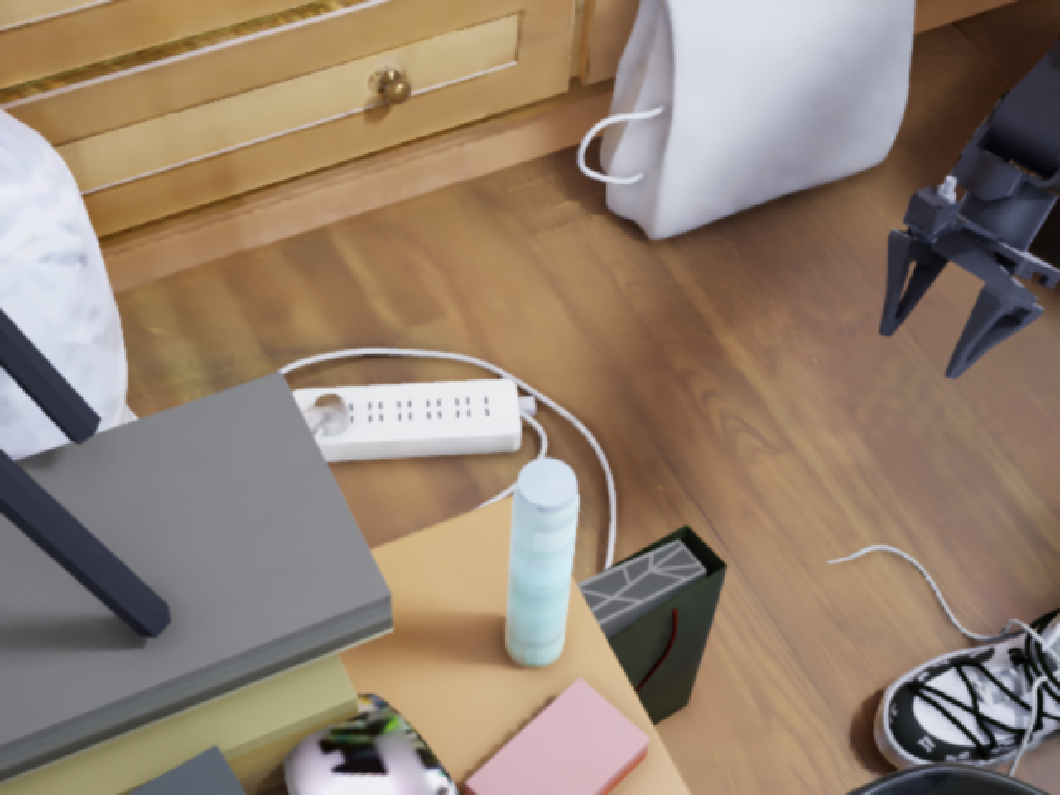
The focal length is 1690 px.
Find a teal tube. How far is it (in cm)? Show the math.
Location: (537, 520)
Edge pixels: (510, 561), (573, 564)
Apparent size = sqrt((573 - 510)^2 + (564 - 561)^2) = 63 px
Physical size ≈ 3.1 cm
Distance = focal length * physical size / apparent size = 1690 * 3.1 / 63 = 83.2 cm
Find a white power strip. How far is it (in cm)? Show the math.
Location: (385, 428)
Edge pixels: (412, 384), (416, 457)
Apparent size = sqrt((416 - 412)^2 + (457 - 384)^2) = 73 px
Physical size ≈ 7.0 cm
Distance = focal length * physical size / apparent size = 1690 * 7.0 / 73 = 162.1 cm
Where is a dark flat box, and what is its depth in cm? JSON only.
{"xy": [181, 593], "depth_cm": 80.7}
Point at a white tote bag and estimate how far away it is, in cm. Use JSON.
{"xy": [792, 75], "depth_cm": 165.4}
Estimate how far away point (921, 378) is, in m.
1.646
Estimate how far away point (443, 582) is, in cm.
94.3
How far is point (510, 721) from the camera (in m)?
0.893
